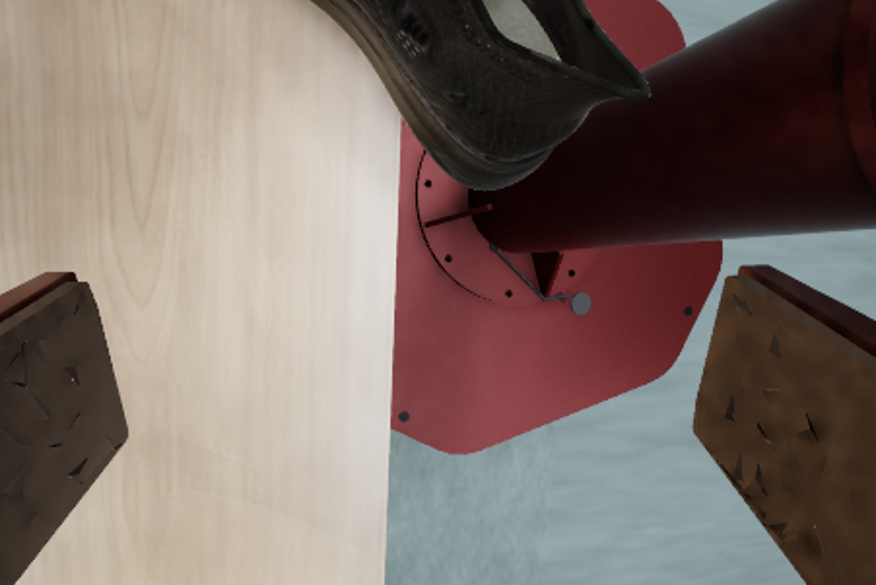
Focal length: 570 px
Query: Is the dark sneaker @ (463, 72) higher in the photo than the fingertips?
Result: Yes.
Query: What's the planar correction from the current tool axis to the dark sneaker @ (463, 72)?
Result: 1.9 cm right and 3.1 cm up.
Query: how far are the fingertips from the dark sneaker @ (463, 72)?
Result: Approx. 19.6 cm.
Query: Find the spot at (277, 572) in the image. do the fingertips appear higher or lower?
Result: Higher.
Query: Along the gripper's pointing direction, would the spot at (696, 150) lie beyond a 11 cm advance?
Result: Yes.
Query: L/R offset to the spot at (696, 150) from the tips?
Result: 15.6 cm right.
